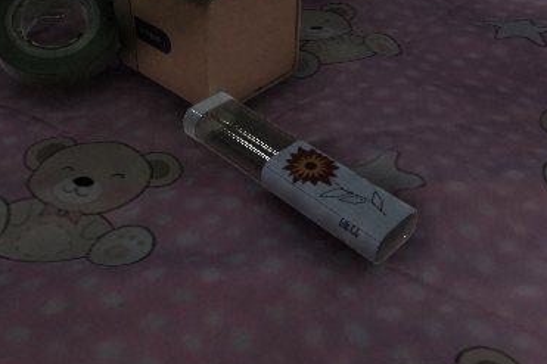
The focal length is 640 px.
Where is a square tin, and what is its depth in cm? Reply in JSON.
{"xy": [226, 22], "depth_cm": 21.0}
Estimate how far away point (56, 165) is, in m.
0.205
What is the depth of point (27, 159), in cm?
20.6
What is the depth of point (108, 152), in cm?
21.0
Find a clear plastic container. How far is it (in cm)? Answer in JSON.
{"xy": [376, 235], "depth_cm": 16.7}
